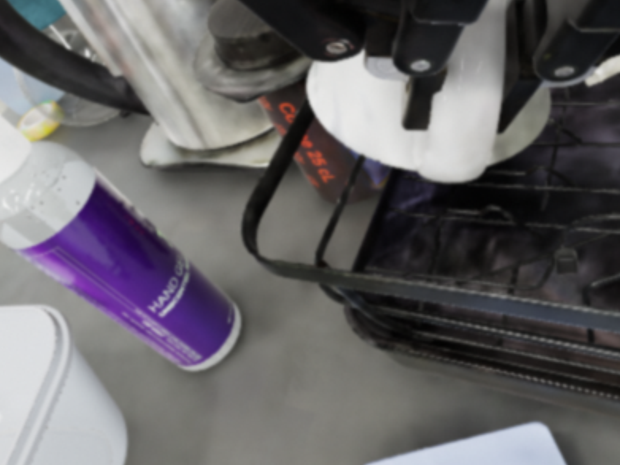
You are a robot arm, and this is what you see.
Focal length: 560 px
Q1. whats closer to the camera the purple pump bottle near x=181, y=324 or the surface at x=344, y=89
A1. Looks like the surface at x=344, y=89.

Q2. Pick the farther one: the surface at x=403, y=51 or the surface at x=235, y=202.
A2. I'd go with the surface at x=235, y=202.

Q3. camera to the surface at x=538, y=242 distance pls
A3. It's roughly 0.275 m from the lens.

